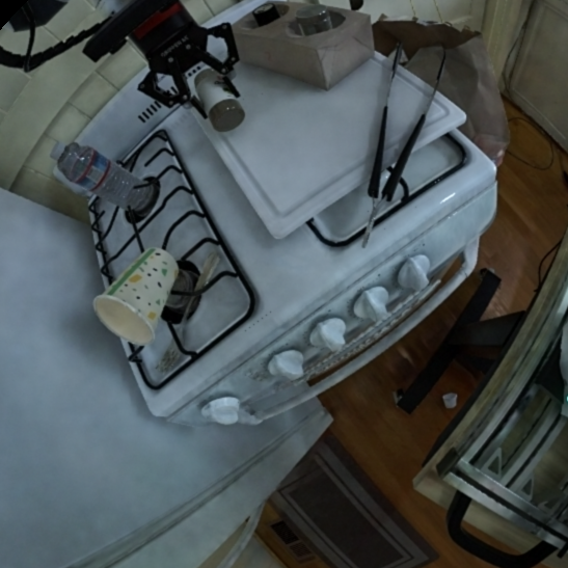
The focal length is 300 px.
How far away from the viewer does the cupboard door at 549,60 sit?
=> around 67.9 centimeters
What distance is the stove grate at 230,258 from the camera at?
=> around 38.8 centimeters
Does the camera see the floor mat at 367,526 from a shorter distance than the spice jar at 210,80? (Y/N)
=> N
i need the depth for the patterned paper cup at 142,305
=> around 31.9 centimeters
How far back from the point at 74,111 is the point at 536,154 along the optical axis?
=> around 58.6 centimeters
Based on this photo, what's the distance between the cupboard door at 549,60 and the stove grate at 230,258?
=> around 164.6 centimeters
